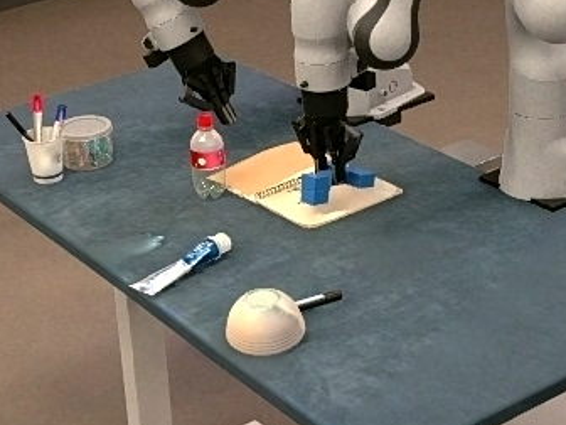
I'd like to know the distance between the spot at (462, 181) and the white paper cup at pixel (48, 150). around 2.3 feet
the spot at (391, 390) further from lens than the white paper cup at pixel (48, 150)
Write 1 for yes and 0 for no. 0
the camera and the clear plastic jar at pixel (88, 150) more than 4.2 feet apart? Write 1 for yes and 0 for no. 1
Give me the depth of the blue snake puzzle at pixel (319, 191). around 8.4 feet
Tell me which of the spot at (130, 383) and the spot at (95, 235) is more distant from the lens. the spot at (130, 383)
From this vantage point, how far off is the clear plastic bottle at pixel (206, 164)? around 8.6 feet
